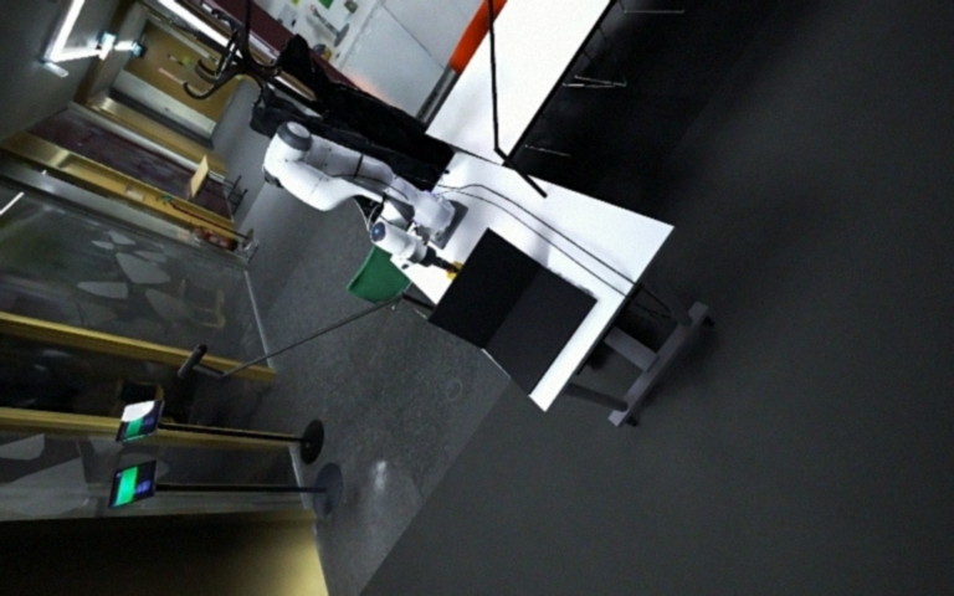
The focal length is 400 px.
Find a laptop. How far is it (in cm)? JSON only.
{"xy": [496, 319], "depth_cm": 129.5}
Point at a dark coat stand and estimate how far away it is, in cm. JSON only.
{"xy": [246, 63], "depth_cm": 181.2}
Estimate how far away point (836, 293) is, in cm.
137.7
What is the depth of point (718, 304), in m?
1.609
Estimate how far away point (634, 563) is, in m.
1.502
